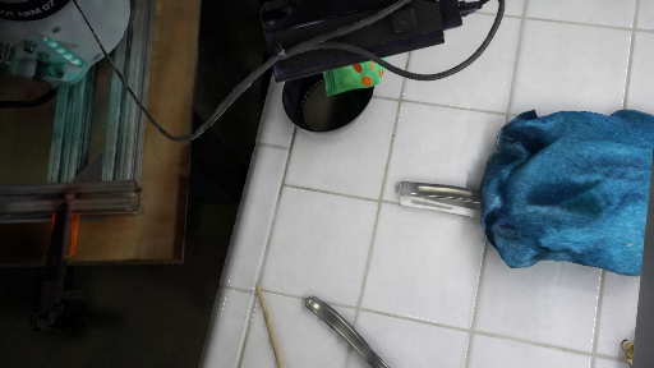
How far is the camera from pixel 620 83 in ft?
2.593

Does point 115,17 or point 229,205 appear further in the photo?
point 229,205

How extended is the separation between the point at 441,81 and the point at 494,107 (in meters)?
0.063

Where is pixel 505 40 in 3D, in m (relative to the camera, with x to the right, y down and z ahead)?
(0.188, -0.151, 0.825)

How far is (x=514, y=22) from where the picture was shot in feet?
2.720

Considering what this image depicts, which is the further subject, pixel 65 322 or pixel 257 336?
pixel 65 322

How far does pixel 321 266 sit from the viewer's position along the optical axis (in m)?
0.787

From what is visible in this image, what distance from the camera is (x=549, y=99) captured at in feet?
2.618

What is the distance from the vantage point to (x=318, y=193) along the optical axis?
0.810 m

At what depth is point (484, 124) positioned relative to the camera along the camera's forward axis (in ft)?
2.630

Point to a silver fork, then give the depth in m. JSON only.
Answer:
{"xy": [335, 325], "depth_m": 0.760}

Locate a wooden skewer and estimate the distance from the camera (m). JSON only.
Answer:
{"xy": [266, 313], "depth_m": 0.779}

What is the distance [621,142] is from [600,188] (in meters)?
0.065

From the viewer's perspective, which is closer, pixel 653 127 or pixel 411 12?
pixel 411 12

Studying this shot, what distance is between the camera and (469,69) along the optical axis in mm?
822

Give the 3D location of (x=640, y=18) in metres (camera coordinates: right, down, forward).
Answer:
(0.323, -0.171, 0.807)

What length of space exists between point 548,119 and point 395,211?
0.175 metres

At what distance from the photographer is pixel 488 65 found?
82.0 centimetres

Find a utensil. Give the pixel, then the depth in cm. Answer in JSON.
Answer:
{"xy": [463, 211], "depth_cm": 76.8}

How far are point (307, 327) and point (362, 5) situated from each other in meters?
0.334
